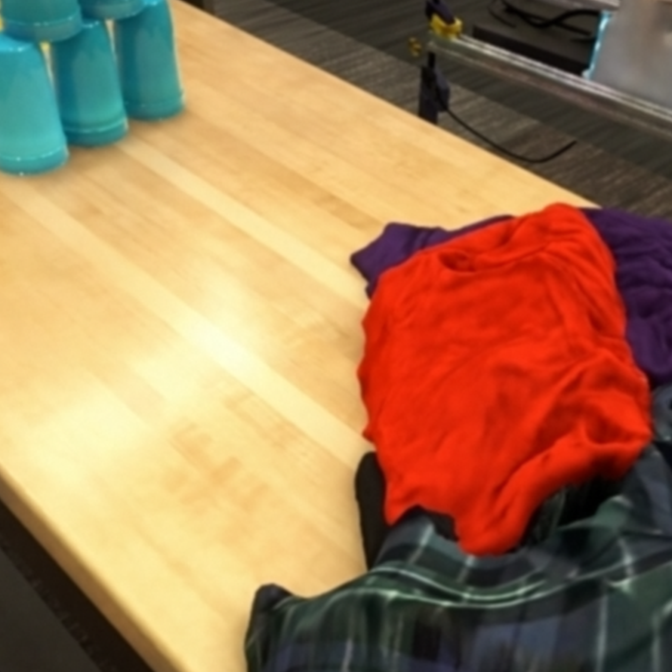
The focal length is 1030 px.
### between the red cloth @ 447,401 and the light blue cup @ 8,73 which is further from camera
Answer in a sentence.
Seen from the camera, of the red cloth @ 447,401 and the light blue cup @ 8,73 the further one is the light blue cup.

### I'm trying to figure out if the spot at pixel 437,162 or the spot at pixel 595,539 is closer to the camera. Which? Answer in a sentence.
Of the spot at pixel 437,162 and the spot at pixel 595,539, nearest the camera position is the spot at pixel 595,539.

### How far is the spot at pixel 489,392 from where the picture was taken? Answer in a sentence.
By my estimate, the spot at pixel 489,392 is 621 mm from the camera.

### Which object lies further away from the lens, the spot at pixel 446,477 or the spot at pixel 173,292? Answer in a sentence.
Of the two, the spot at pixel 446,477 and the spot at pixel 173,292, the farther is the spot at pixel 173,292.

